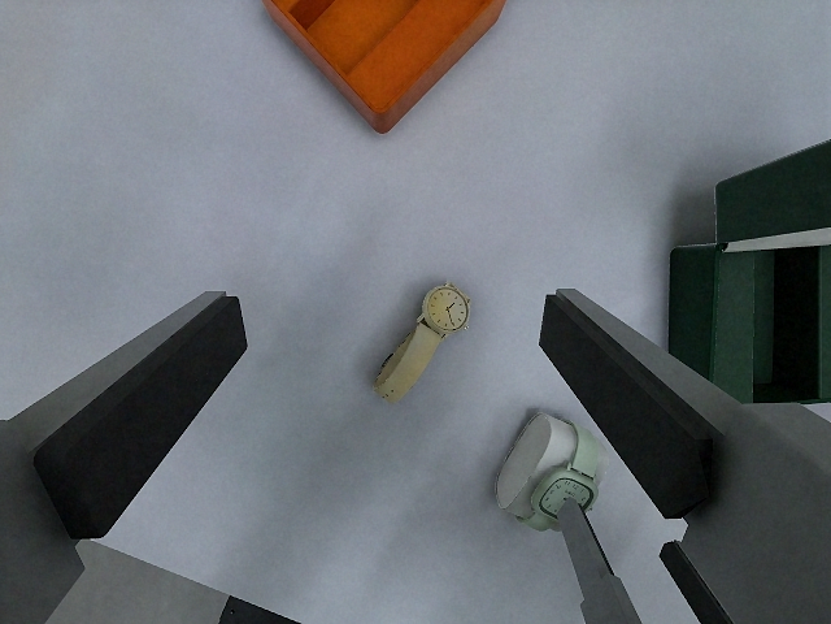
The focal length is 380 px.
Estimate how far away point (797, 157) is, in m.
0.178
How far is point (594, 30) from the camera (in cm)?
24.6
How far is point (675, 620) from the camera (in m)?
0.309
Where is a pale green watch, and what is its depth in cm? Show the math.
Position in the image: (583, 488)
Opposite edges: (543, 531), (591, 434)
Apparent size = sqrt((591 - 543)**2 + (531 - 434)**2) = 108 px
Actual size ~ 7.1 cm
Distance from the camera = focal length * actual size / apparent size = 380 * 7.1 / 108 = 25.0 cm
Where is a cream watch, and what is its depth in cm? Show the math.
Position in the image: (421, 347)
Opposite edges: (372, 389), (464, 293)
Apparent size = sqrt((464 - 372)**2 + (389 - 293)**2) = 133 px
Actual size ~ 8.6 cm
Distance from the camera = focal length * actual size / apparent size = 380 * 8.6 / 133 = 24.6 cm
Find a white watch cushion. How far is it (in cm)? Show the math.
Position in the image: (513, 481)
Opposite edges: (506, 510), (562, 421)
Apparent size = sqrt((562 - 506)**2 + (510 - 421)**2) = 105 px
Actual size ~ 6.9 cm
Distance from the camera = focal length * actual size / apparent size = 380 * 6.9 / 105 = 25.0 cm
